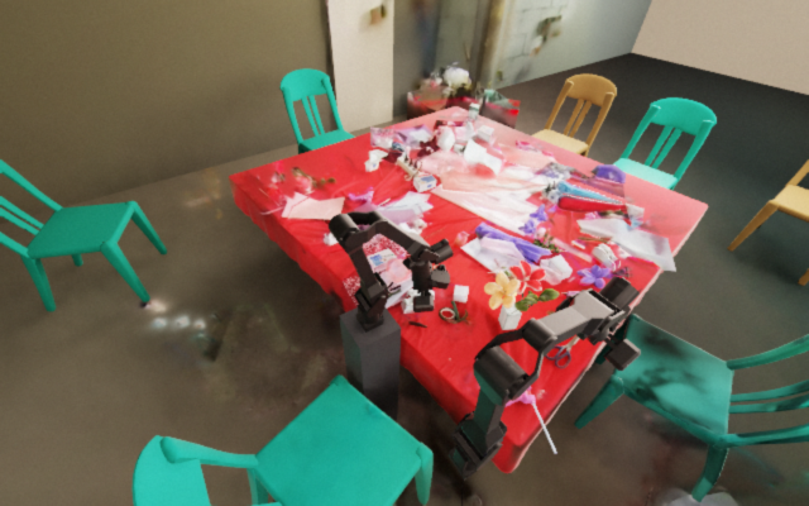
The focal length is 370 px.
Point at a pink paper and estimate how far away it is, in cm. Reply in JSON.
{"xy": [307, 209], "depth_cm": 174.9}
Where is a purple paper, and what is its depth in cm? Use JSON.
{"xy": [537, 252], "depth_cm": 150.0}
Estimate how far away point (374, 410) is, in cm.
113.7
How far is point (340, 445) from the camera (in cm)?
105.9
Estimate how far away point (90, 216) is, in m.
1.856
